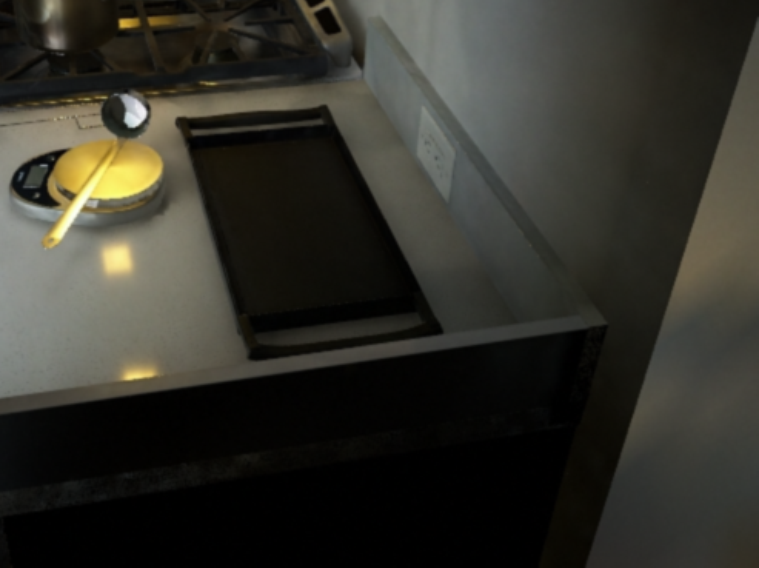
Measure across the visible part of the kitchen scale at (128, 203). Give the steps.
Real size ≈ 7.7 cm
Opposite edges: (101, 180), (152, 213)
Size in pixels = √((152 - 101)² + (213 - 180)²) = 61 px
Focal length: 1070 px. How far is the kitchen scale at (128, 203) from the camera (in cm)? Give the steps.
Depth = focal length · real size / size in pixels = 1070 · 7.7 / 61 = 135.1 cm
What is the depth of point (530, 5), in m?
1.147
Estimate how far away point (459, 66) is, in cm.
136.1
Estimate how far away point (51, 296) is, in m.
1.247
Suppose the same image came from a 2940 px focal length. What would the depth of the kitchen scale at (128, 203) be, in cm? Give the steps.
Depth = focal length · real size / size in pixels = 2940 · 7.7 / 61 = 371.1 cm
